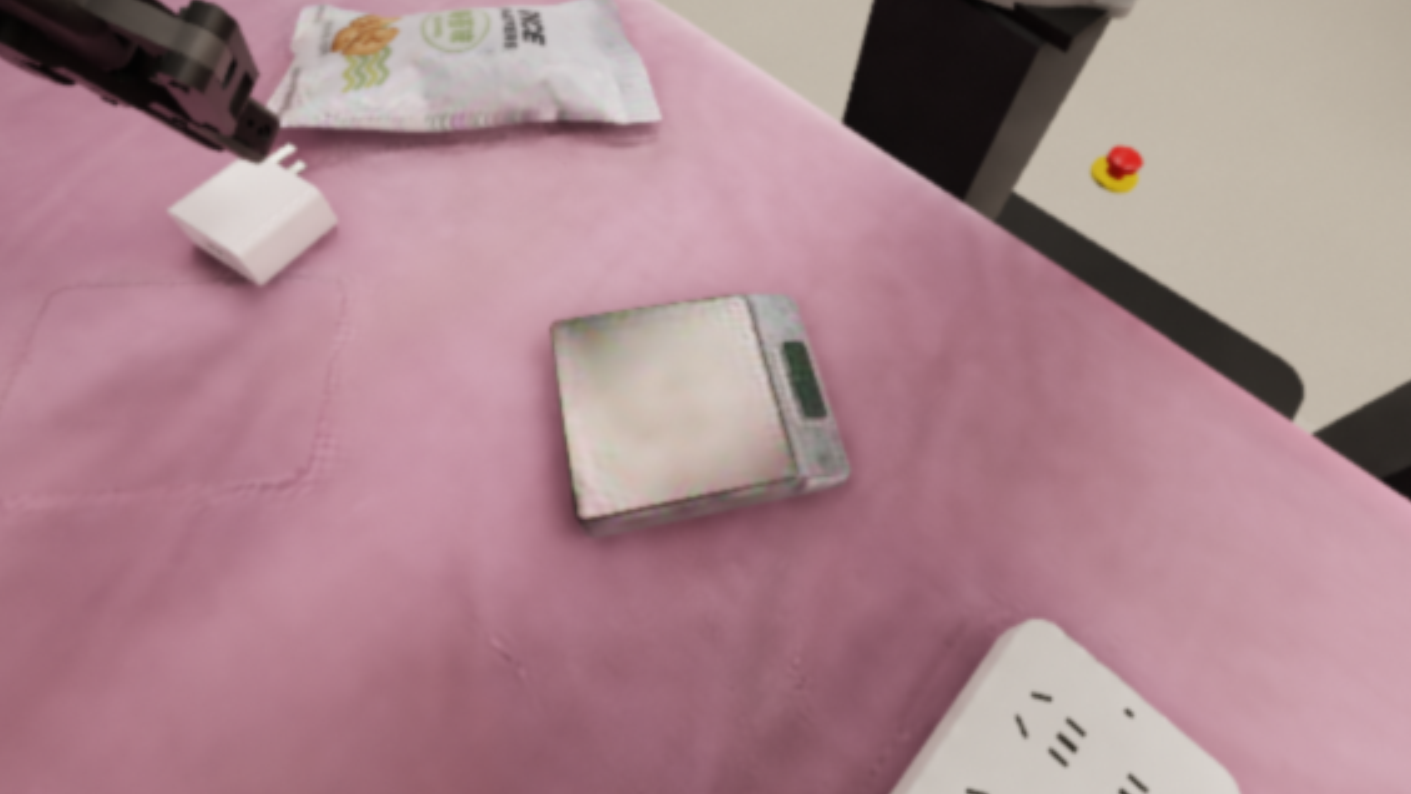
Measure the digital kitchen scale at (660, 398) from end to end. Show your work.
True size ≈ 12.1 cm
Opposite edges: (563, 431), (821, 380)
Size in pixels = sqrt((821 - 563)^2 + (431 - 380)^2) = 263 px
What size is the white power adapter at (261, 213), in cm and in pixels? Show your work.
True size ≈ 5.8 cm
Opposite edges: (207, 252), (305, 182)
Size in pixels = sqrt((305 - 207)^2 + (252 - 182)^2) = 120 px
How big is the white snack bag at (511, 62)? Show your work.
True size ≈ 20.2 cm
Opposite edges: (287, 72), (638, 57)
Size in pixels = sqrt((638 - 287)^2 + (72 - 57)^2) = 351 px
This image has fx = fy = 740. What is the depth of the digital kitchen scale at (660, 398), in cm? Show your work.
Depth = focal length * true size / size in pixels = 740 * 12.1 / 263 = 34.0 cm
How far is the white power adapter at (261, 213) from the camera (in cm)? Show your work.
Depth = focal length * true size / size in pixels = 740 * 5.8 / 120 = 35.8 cm
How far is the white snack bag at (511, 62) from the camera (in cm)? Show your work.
Depth = focal length * true size / size in pixels = 740 * 20.2 / 351 = 42.6 cm
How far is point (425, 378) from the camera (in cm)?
35.2
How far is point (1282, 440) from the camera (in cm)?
36.8
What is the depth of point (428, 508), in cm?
32.1
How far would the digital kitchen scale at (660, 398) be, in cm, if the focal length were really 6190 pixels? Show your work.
Depth = focal length * true size / size in pixels = 6190 * 12.1 / 263 = 284.8 cm
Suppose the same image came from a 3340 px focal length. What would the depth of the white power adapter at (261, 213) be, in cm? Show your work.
Depth = focal length * true size / size in pixels = 3340 * 5.8 / 120 = 161.4 cm
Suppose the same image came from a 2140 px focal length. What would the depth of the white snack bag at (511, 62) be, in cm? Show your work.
Depth = focal length * true size / size in pixels = 2140 * 20.2 / 351 = 123.2 cm
